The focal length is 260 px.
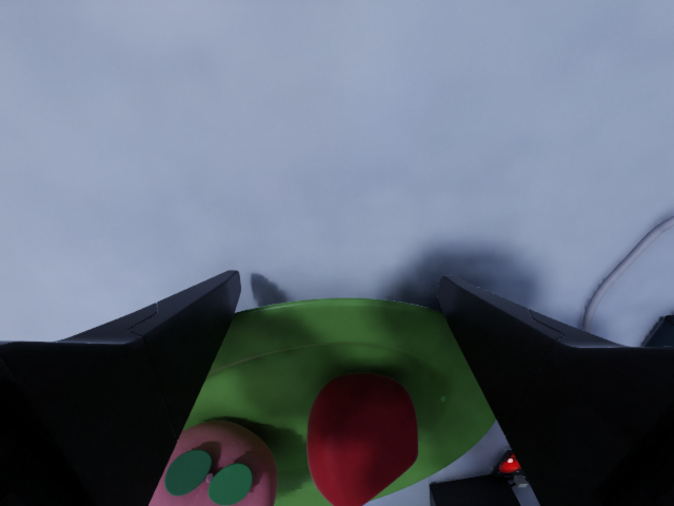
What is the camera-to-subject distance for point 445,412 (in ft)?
0.465

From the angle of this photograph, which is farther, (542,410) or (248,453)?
(248,453)

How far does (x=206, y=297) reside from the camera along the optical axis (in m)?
0.080

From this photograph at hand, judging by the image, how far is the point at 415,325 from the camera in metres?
0.110

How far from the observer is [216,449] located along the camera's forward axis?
0.410 ft

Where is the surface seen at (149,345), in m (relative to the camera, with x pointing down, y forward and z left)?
(0.021, 0.058, 0.043)

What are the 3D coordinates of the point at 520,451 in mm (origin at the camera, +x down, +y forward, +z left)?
(56, 72, -52)

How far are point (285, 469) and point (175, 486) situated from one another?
0.081 metres

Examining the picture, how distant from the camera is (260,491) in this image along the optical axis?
0.394 feet

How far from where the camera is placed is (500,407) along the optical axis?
0.079 metres

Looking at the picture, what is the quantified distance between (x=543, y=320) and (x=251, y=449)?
143 millimetres

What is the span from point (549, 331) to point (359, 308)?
0.193 ft

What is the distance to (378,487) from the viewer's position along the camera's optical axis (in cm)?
10.2

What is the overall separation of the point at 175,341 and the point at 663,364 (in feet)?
0.333

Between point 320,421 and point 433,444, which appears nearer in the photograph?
point 320,421

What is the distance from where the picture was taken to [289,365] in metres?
0.132

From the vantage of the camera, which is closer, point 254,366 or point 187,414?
point 187,414
